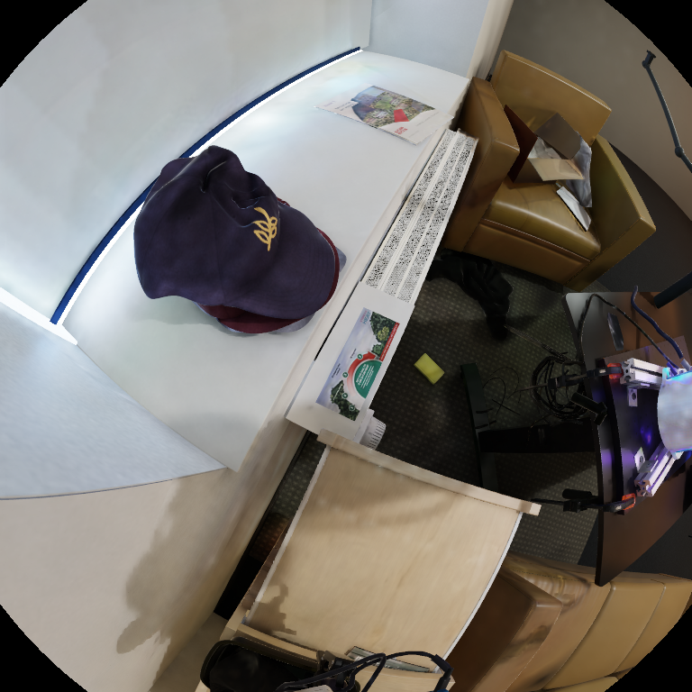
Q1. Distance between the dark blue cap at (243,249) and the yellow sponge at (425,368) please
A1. Approx. 99.0 cm.

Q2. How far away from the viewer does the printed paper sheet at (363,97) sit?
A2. Approx. 57.2 cm.

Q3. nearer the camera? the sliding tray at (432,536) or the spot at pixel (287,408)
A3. The sliding tray at (432,536).

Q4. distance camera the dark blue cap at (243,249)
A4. Approx. 27.1 cm.

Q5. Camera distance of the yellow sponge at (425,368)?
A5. Approx. 115.0 cm.

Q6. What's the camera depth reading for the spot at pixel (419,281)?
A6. Approx. 59.6 cm.

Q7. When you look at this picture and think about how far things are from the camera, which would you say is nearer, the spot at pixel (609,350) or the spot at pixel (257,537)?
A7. The spot at pixel (609,350).

